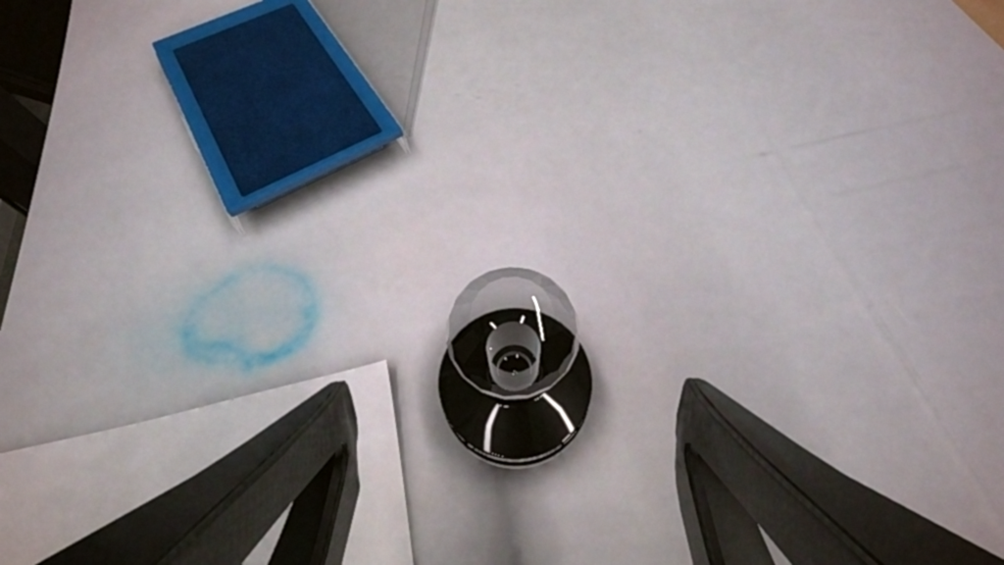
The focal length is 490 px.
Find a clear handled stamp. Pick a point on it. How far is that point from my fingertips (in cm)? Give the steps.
Where the fingertips would meet: pixel (511, 407), depth ≈ 9.9 cm
Clear handled stamp: pixel (533, 379), depth ≈ 11.4 cm
Forward = object depth − fingertip depth = 11.4 − 9.9 = 1.5 cm
Right of the fingertips ≈ 0.6 cm
Down from the fingertips ≈ -0.3 cm
Straight-line distance = √(forward² + right² + down²) = √(1.5² + 0.6² + (-0.3)²) = 1.6 cm
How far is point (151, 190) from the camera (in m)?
0.234
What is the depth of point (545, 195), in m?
0.226
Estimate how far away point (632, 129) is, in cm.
24.2
